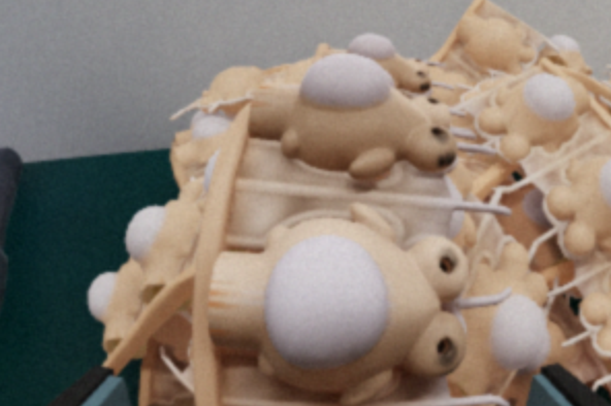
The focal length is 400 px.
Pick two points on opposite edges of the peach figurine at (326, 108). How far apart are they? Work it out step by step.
Physical size ≈ 4.4 cm
Opposite edges: (256, 88), (457, 146)
Apparent size = √((457 − 256)² + (146 − 88)²) = 209 px
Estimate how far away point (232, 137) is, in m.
0.083
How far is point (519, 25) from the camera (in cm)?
19.0
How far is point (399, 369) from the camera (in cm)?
6.5
